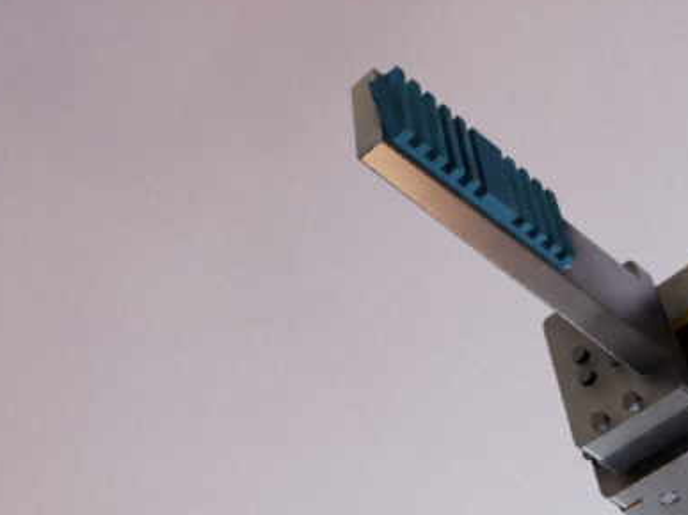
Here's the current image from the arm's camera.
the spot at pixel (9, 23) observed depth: 0.840m.
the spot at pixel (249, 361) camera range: 0.861m.
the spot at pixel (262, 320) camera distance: 0.858m.
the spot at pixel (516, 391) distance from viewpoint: 0.859m.
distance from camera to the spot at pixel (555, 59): 0.834m.
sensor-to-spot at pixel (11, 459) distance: 0.872m.
